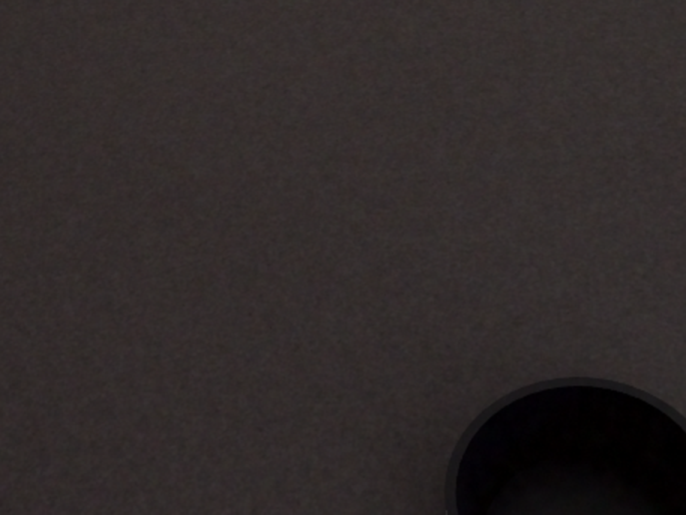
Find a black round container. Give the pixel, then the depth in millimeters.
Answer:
(605, 487), 1135 millimeters

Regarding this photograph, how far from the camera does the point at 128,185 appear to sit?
1347mm

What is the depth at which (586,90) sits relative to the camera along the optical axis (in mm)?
1362

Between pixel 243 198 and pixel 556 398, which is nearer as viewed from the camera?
pixel 556 398

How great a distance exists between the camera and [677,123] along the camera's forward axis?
1.331 m

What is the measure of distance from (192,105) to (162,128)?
0.034 meters

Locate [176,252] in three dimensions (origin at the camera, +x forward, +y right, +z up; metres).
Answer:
(1.299, -0.130, 0.003)

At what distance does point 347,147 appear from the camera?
1.349 m

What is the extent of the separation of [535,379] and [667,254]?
0.483 feet

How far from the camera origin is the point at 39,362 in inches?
49.06

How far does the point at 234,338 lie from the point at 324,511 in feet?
0.531

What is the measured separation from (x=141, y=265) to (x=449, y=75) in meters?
0.305

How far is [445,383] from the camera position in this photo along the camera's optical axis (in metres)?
1.202

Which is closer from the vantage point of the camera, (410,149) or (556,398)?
(556,398)

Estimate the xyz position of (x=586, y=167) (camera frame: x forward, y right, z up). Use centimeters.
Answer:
(131.2, 18.9, 7.0)

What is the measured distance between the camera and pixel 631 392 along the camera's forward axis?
3.626ft

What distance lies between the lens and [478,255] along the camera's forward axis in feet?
4.163
